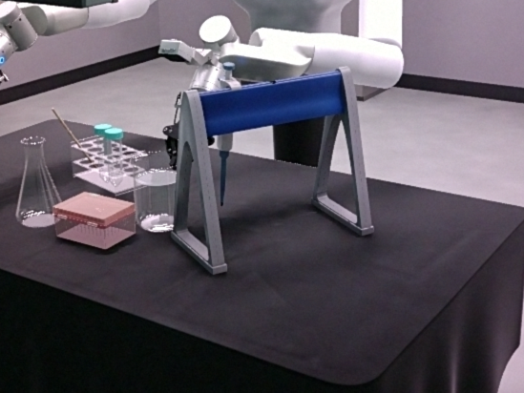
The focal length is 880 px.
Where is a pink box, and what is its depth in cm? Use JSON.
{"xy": [89, 210], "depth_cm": 145.0}
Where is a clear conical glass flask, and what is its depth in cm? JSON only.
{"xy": [41, 195], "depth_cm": 150.7}
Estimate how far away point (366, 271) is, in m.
1.339
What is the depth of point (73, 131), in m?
2.064
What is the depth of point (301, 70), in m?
1.597
